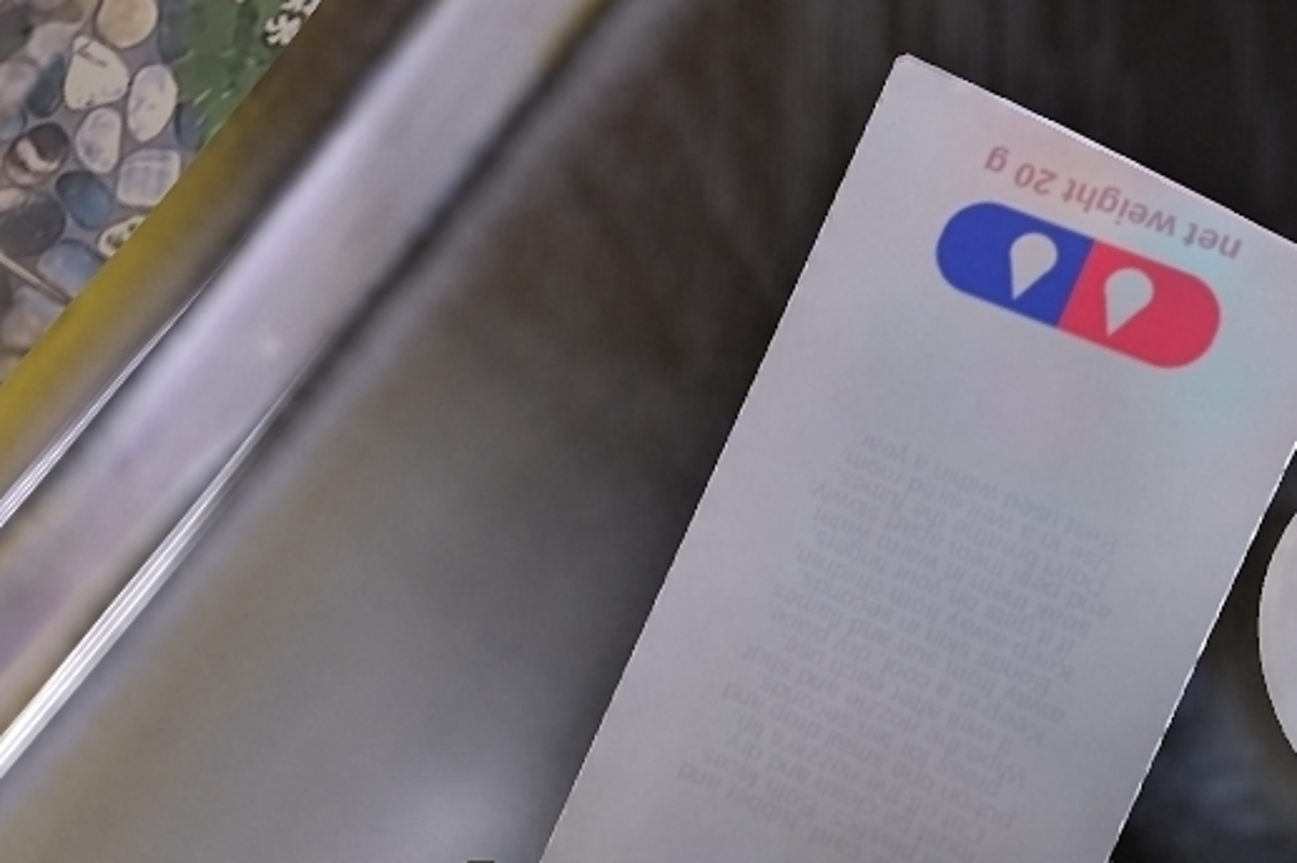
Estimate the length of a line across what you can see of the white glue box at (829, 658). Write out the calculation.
Actual size ≈ 4.4 cm
Opposite edges: (665, 584), (1136, 798)
Size in the image = √((1136 - 665)² + (798 - 584)²) = 517 px
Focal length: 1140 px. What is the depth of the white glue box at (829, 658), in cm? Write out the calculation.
Depth = focal length × actual size / size in the image = 1140 × 4.4 / 517 = 9.7 cm
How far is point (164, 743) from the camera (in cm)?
12.8
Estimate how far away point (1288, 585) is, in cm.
10.8
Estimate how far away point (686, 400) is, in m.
0.128
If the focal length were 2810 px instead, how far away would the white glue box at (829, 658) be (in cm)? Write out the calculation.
Depth = focal length × actual size / size in the image = 2810 × 4.4 / 517 = 23.9 cm
